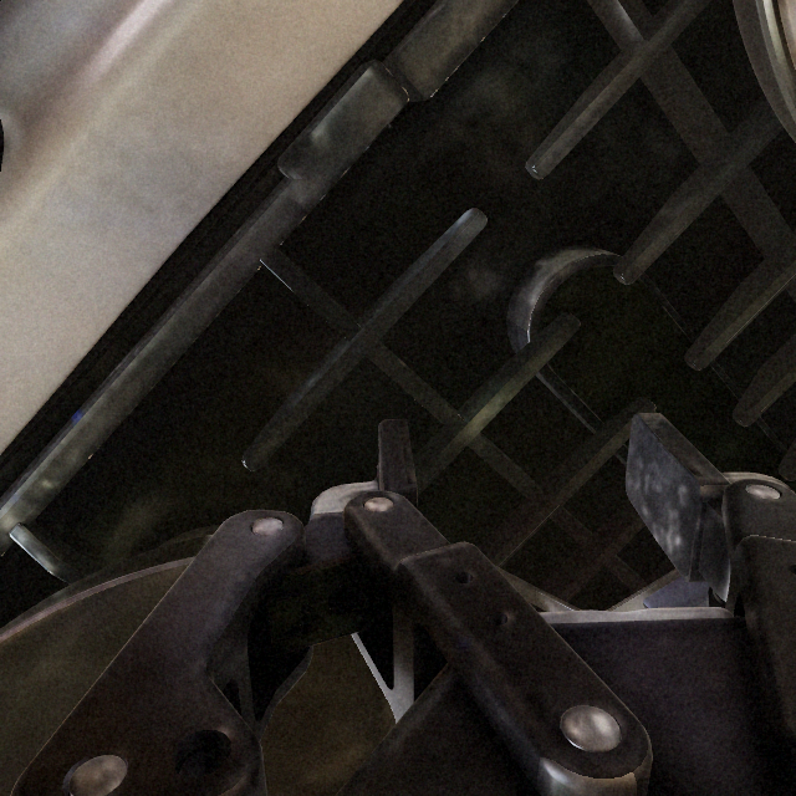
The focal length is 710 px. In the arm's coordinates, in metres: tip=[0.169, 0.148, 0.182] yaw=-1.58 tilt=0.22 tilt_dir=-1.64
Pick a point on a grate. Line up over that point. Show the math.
Grate: at (717, 166)
Where the gripper would land: (368, 292)
Offset right in the picture ≈ 0.132 m
Offset up in the picture ≈ 0.053 m
Picture right, in the arm's axes = (cos(yaw), sin(yaw)) = (cos(-1.58), sin(-1.58)) = (-0.009, -1.000)
Picture up, in the arm's axes = (-sin(yaw), cos(yaw)) = (1.000, -0.009)
Move = offset right × picture right + offset up × picture up = 0.132 × (-0.009, -1.000) + 0.053 × (1.000, -0.009) = (0.052, -0.132) m
Goal = tip + move = (0.169, 0.148) + (0.052, -0.132) = (0.221, 0.016) m
Distance to move = √(0.052² + (-0.132)²) = 0.142 m
Lined up already (within 0.02 m)? 0.142 ≥ 0.02, so no
